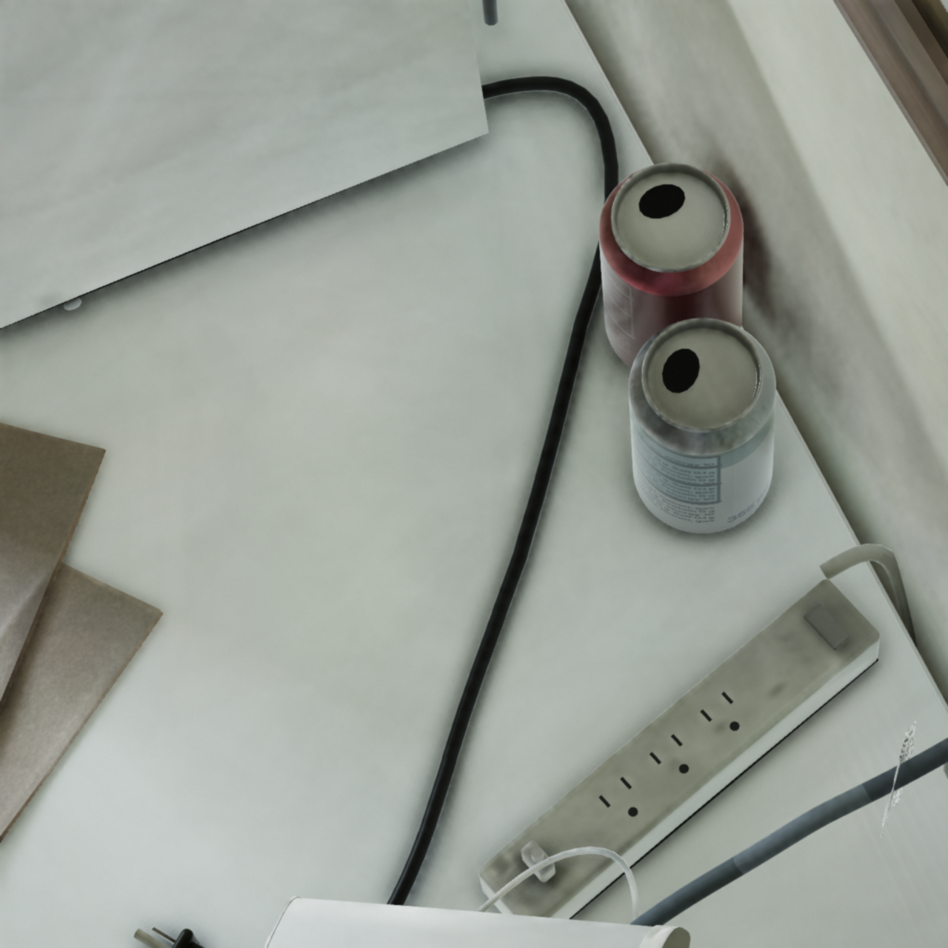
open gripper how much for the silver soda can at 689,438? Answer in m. Around 0.06 m
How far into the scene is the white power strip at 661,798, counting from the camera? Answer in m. Around 1.64 m
